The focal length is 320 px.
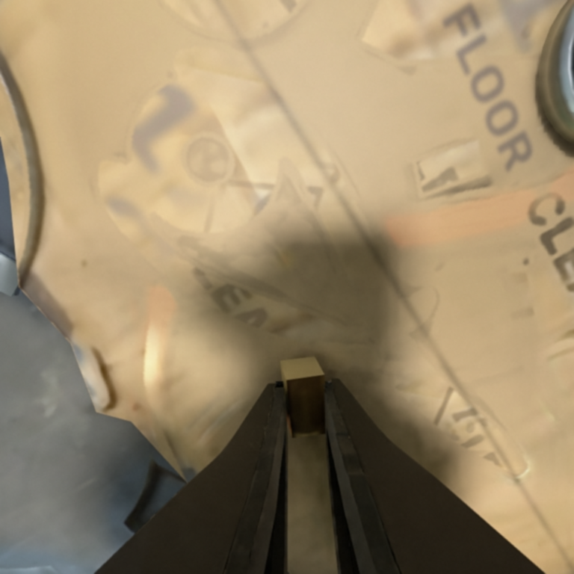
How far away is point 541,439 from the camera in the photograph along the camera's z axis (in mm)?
110

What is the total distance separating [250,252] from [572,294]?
0.323ft

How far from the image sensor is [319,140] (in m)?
0.09

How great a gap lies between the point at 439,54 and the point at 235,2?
2.09 inches

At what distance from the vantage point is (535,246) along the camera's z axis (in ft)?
0.31

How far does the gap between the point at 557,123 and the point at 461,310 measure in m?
0.06

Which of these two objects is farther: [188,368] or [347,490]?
[188,368]

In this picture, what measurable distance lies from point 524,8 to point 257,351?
11.5 cm

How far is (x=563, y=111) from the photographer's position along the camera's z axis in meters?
0.08

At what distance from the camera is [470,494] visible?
0.12 metres

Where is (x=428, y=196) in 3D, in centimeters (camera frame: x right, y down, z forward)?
(4.0, -2.5, 9.1)

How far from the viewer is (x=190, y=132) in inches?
3.43

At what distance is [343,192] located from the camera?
0.297ft

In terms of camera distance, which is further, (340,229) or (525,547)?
(525,547)

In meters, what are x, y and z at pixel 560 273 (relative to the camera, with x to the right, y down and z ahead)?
(0.082, -0.004, 0.096)

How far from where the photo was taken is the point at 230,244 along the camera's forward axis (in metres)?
0.09

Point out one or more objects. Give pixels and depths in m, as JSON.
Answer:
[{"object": "small rectangular block", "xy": [309, 403], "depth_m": 0.089}]

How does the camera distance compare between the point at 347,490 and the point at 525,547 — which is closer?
the point at 347,490
